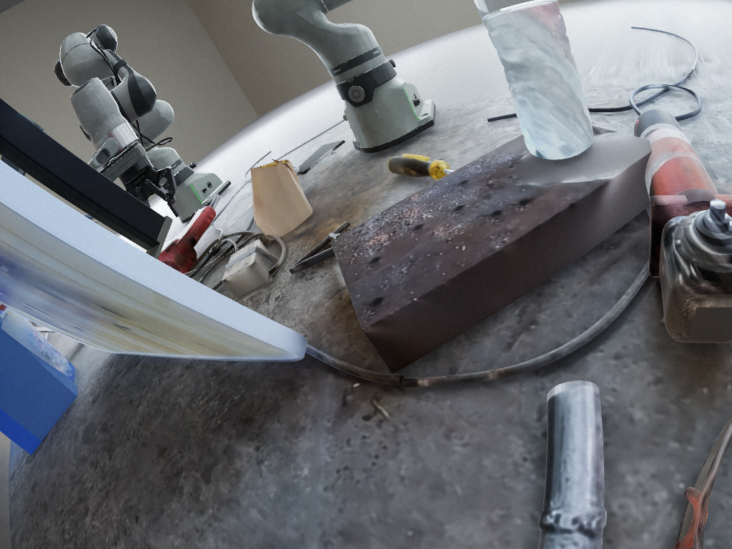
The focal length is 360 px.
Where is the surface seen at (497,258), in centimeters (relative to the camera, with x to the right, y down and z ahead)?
(9.3, -1.1, 24.6)

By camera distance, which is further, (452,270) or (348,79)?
(348,79)

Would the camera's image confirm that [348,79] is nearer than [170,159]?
Yes

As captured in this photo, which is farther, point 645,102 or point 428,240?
point 645,102

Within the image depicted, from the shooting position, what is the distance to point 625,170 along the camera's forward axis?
0.780 ft

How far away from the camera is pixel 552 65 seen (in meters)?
0.233

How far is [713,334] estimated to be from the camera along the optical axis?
0.466 feet

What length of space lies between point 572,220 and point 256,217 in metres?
0.497

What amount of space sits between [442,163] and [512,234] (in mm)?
253

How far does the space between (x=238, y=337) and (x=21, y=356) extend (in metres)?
0.600

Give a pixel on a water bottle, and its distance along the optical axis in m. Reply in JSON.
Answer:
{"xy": [544, 86], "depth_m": 0.247}

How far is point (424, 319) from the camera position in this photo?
257 millimetres

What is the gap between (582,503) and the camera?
12.1cm

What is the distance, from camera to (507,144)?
1.184 ft

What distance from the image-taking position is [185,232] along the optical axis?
0.705 m

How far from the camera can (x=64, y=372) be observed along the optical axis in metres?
0.565

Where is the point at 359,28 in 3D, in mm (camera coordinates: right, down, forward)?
(-12, -444, 554)

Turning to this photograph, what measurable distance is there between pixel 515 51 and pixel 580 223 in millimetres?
149

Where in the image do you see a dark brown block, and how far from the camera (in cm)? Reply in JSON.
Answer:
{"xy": [533, 214], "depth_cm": 25.3}
